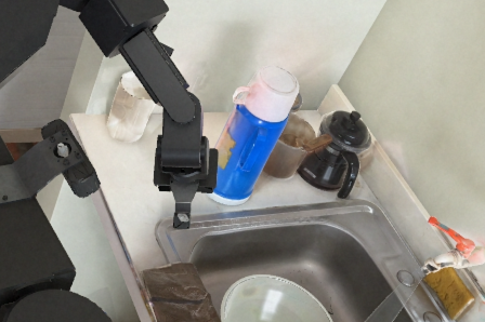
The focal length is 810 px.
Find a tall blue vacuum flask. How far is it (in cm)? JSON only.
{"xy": [241, 152], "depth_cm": 155.7}
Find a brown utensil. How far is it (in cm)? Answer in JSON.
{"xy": [313, 144], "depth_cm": 165.3}
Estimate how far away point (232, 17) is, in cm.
164.5
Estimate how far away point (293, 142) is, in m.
1.737
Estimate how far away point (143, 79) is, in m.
1.203
